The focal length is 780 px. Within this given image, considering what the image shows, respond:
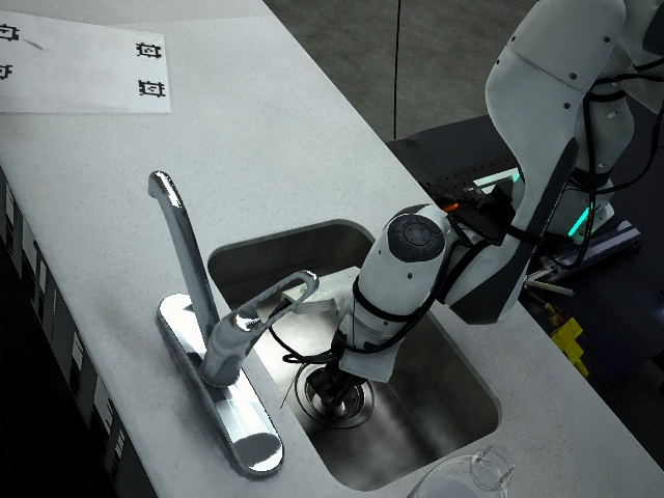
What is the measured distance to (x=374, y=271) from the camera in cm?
90.7

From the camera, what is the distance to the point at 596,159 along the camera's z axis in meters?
1.299

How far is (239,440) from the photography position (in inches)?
32.86

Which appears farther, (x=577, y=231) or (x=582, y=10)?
(x=577, y=231)

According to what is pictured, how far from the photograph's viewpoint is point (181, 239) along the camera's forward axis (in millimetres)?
868

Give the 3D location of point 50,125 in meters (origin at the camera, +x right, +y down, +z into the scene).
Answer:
(-0.399, -0.176, 1.103)

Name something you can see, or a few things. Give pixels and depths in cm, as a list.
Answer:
- faucet base plate (245, 433): 84.2 cm
- chrome faucet lever handle (228, 347): 81.9 cm
- chrome faucet spout (180, 223): 87.0 cm
- white printed paper sheet (32, 40): 121.5 cm

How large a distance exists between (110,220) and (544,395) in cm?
61.4

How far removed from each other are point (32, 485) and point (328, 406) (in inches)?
32.93

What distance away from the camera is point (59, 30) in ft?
4.121

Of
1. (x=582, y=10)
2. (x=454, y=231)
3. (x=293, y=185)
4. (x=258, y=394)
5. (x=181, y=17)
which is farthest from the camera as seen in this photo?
(x=181, y=17)

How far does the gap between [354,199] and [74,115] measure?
0.430 meters

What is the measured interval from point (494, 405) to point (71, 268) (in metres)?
0.566

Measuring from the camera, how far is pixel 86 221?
1.000 metres

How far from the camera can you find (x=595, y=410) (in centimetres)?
103.7

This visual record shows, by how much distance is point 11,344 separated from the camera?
4.452 feet

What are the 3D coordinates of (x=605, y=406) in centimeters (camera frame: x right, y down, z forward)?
(36.8, 21.2, 104.8)

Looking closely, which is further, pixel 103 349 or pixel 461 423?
pixel 461 423
